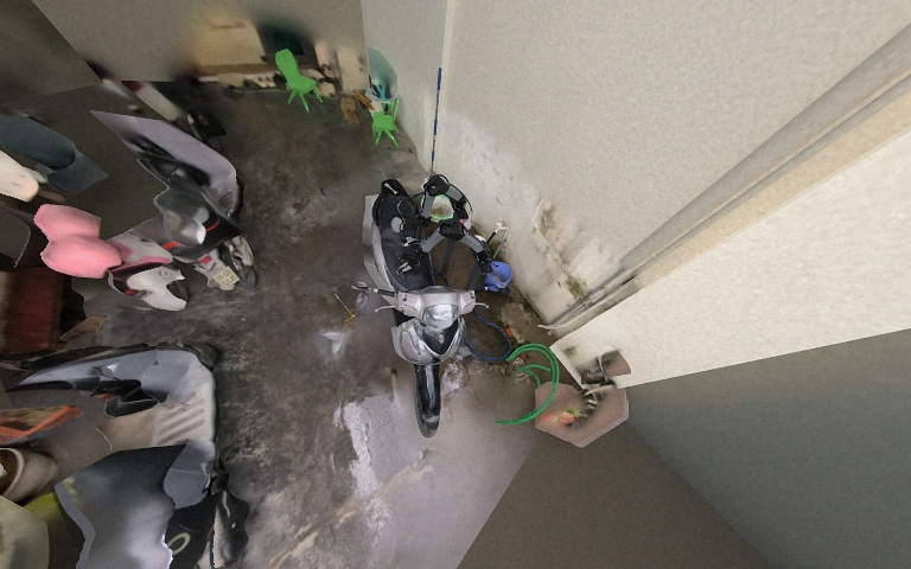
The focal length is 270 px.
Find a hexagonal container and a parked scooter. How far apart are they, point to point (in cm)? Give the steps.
Hexagonal container: pixel (572, 420), depth ≈ 189.5 cm
Parked scooter: pixel (189, 213), depth ≈ 186.0 cm
Difference in the image plane ≈ 305.3 cm
Depth difference = 189.5 − 186.0 = 3.5 cm
Total distance = √(difference in the image plane² + depth difference²) = √(305.3² + 3.5²) = 305.3 cm
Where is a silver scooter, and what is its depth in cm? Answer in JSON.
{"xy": [431, 319], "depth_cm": 143.8}
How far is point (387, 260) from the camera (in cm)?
190.7
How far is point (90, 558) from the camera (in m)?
1.046
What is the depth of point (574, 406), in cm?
196.7
